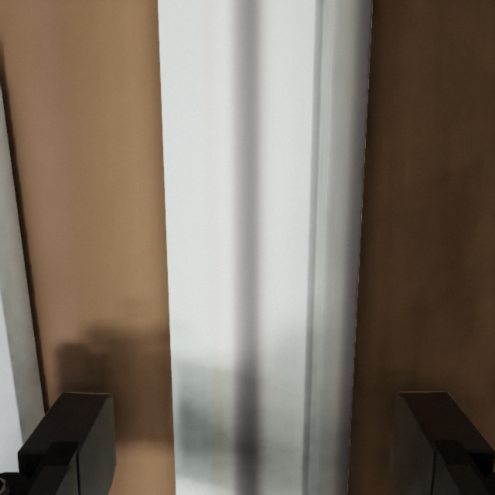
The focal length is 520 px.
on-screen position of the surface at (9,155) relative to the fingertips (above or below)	above
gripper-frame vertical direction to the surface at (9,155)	up
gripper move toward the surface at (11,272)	left 4.4cm; up 2.7cm; forward 0.8cm
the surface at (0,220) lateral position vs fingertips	left 4.4cm
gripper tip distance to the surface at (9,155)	6.6cm
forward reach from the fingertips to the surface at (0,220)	0.7cm
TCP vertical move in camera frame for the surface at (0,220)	up
